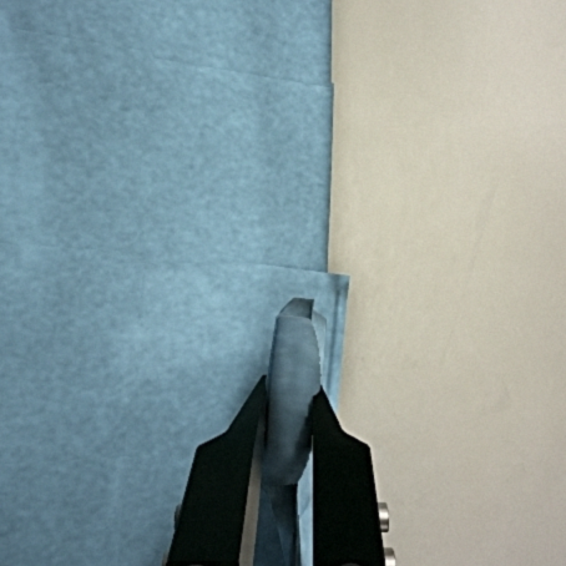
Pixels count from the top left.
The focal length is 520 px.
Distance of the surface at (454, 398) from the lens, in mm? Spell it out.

two hundred thirty-three millimetres

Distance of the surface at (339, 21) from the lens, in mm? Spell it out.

two hundred thirteen millimetres

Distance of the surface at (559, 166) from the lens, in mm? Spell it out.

two hundred fifty-two millimetres

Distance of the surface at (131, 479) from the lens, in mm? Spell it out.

one hundred eighty-five millimetres

